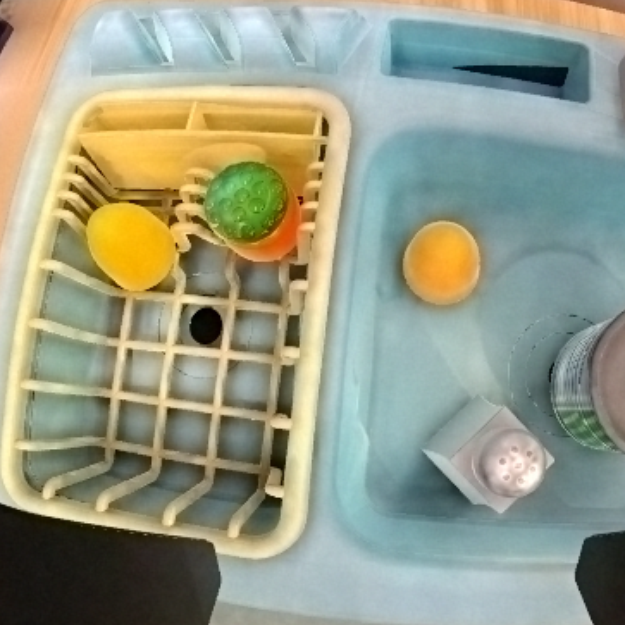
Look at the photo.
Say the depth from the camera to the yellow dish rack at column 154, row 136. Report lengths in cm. roughly 22.0 centimeters
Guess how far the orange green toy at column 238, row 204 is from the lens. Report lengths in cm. roughly 20.0 centimeters
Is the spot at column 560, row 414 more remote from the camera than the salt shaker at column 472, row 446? yes
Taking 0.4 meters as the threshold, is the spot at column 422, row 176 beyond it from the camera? no
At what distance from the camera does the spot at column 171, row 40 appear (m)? roughly 0.213 meters
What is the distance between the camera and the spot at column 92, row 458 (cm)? roughly 25.7 centimeters
